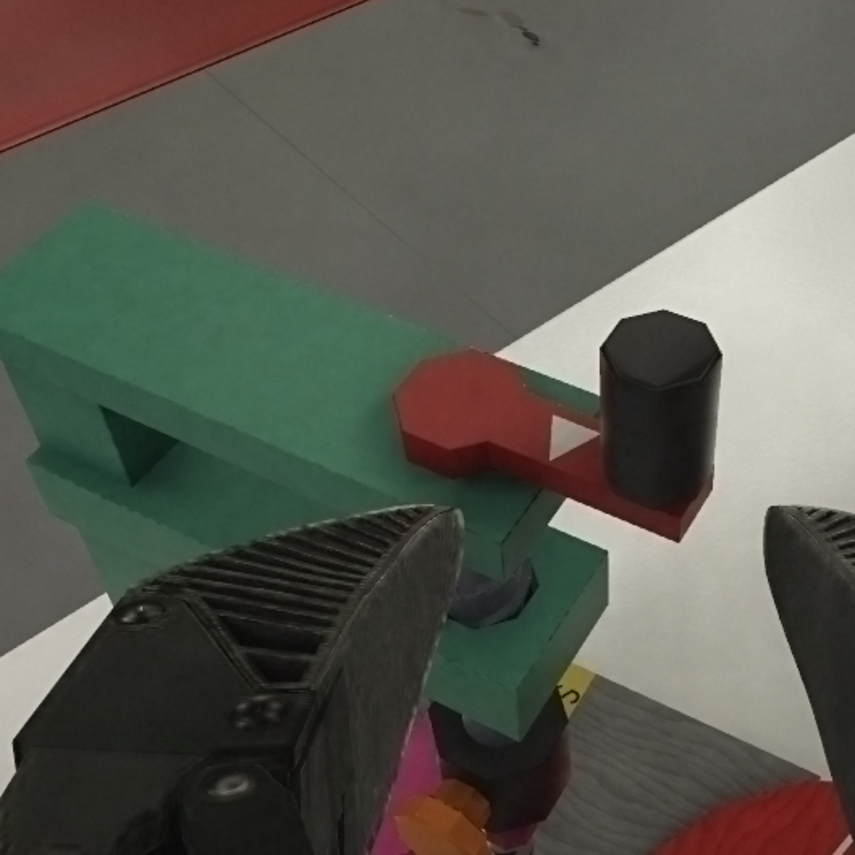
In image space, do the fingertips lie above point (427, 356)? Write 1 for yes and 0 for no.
0.

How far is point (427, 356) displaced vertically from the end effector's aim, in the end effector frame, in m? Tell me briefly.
0.006m up in the tool frame.

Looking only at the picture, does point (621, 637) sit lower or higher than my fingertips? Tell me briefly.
Point (621, 637) is lower in the picture.

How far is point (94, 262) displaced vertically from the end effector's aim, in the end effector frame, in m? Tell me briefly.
0.021m up in the tool frame.

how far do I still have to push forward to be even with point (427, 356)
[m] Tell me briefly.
0.079m ahead.

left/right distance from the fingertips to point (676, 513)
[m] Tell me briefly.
Around 0.011m to the right.

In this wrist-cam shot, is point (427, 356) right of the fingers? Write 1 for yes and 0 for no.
0

